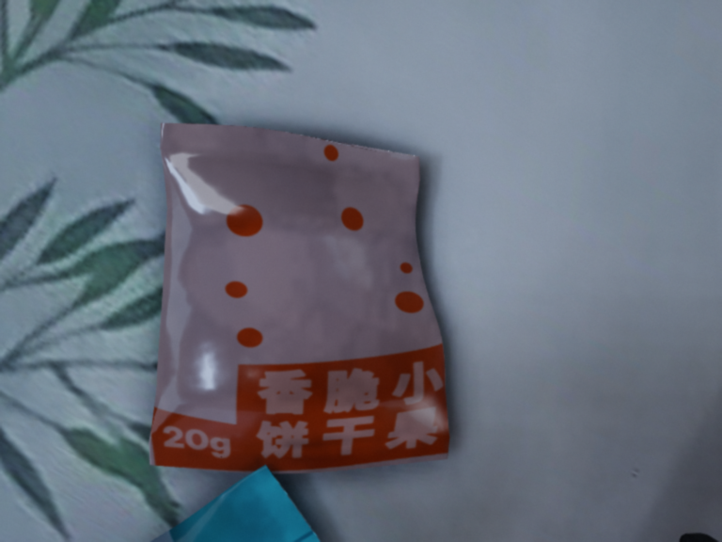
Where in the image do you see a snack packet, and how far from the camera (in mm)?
(277, 272), 157 mm

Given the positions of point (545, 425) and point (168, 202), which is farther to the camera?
point (545, 425)

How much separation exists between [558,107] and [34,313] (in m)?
0.114

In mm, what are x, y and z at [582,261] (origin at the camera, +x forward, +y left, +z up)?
(174, -46, 2)

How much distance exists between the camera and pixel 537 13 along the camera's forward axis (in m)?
0.171

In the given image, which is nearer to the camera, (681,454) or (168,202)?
(168,202)

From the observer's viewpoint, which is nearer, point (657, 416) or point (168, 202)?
point (168, 202)

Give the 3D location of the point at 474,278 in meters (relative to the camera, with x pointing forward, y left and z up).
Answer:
(0.173, -0.023, -0.002)

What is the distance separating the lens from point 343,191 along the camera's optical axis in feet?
0.517

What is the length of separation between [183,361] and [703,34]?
0.405ft

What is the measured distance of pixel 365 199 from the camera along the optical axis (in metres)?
0.159

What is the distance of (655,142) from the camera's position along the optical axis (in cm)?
17.3

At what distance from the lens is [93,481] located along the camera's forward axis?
0.567 ft

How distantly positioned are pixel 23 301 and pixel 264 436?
5.6 cm

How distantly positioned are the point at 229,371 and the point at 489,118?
72 mm

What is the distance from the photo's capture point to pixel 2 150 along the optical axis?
0.168 meters

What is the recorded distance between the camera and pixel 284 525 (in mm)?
168

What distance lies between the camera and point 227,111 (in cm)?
16.9
